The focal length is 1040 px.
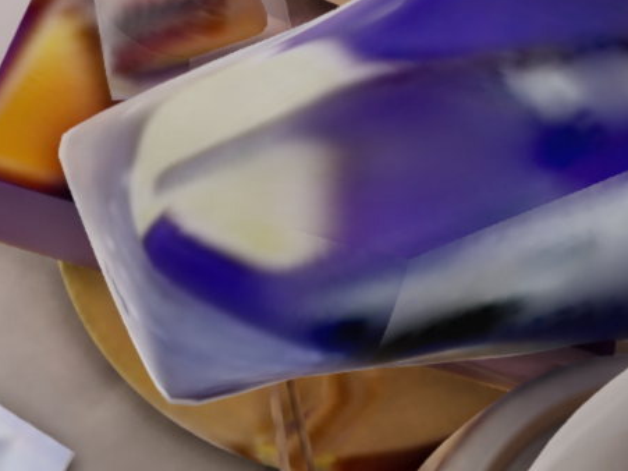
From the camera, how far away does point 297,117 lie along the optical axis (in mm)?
263

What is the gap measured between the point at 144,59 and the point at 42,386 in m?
0.141

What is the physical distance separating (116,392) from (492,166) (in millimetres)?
192

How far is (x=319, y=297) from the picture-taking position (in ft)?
0.900

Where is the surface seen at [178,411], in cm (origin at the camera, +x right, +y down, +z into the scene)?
(-4.9, 6.3, 38.4)

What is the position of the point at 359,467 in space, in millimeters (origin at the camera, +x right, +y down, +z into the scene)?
(16, 83, 385)

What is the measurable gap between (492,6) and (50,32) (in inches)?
6.20

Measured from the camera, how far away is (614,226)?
0.984 feet

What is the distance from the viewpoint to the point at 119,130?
0.289 meters

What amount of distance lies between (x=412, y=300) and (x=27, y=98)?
5.93 inches

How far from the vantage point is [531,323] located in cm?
31.2

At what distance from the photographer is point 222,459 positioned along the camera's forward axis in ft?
1.302

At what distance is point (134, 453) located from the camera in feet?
1.290

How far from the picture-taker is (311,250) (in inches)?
10.62

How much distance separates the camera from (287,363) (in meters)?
0.291

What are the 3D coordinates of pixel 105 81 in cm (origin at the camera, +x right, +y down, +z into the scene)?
(-7.1, -5.3, 35.1)
